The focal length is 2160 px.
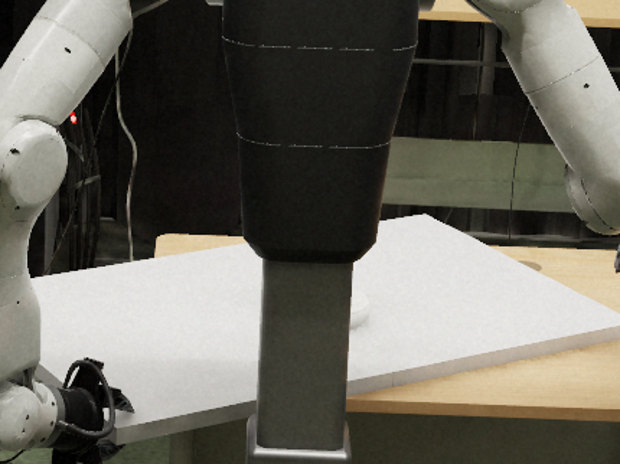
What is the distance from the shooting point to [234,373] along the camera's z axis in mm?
2766

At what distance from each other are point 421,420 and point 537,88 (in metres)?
1.006

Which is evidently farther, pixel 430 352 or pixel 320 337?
pixel 430 352

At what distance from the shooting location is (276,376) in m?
2.452

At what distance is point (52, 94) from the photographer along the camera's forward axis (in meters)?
2.261

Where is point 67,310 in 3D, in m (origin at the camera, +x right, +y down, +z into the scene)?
(-0.331, 0.107, 2.942)

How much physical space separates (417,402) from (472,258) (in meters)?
0.491

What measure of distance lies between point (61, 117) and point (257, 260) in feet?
3.019

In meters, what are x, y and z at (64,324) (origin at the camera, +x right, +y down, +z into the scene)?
(-0.329, 0.125, 2.892)

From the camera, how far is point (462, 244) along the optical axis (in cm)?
327.6

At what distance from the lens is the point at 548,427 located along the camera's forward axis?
3274mm

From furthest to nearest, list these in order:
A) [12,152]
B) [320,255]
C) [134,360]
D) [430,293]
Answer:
[430,293] → [134,360] → [320,255] → [12,152]

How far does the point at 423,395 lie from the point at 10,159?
77.9 cm

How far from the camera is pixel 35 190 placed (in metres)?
2.265

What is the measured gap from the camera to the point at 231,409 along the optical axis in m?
2.677

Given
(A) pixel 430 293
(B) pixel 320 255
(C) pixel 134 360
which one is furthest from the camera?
(A) pixel 430 293

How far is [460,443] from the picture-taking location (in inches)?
129.09

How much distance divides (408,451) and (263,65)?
1.122m

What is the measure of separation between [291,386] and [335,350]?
0.065 m

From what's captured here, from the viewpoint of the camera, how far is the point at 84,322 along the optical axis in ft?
9.533

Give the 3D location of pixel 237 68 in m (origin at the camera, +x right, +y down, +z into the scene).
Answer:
(-0.078, -0.176, 2.315)

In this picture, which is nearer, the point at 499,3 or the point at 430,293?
the point at 499,3

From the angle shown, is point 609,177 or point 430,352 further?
point 430,352
